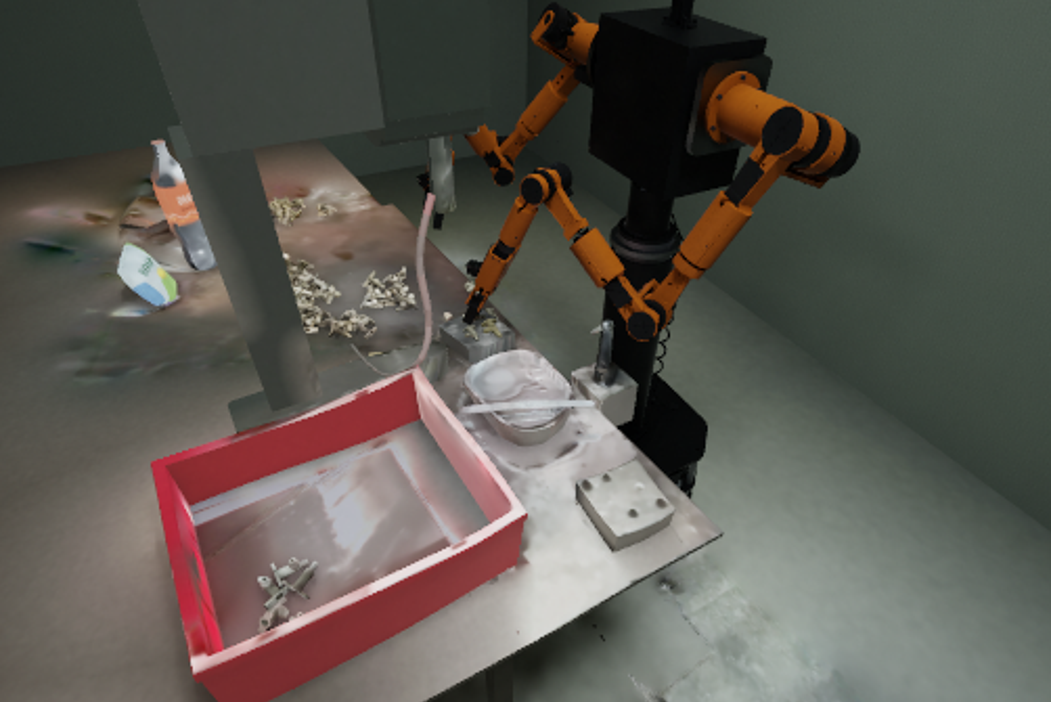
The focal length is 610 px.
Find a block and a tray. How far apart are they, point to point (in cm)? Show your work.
Block: pixel (641, 506), depth ≈ 108.0 cm
Tray: pixel (547, 384), depth ≈ 130.7 cm
Gap across the image ≈ 27.5 cm
Depth gap = 130.7 − 108.0 = 22.7 cm
Distance = √(gap across the image² + depth gap²) = √(27.5² + 22.7²) = 35.7 cm
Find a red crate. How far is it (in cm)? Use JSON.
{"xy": [348, 457], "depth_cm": 114.9}
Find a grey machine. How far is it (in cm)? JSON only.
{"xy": [235, 36], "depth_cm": 80.8}
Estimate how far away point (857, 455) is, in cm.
235.0
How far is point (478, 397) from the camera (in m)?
1.256
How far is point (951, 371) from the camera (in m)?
2.244
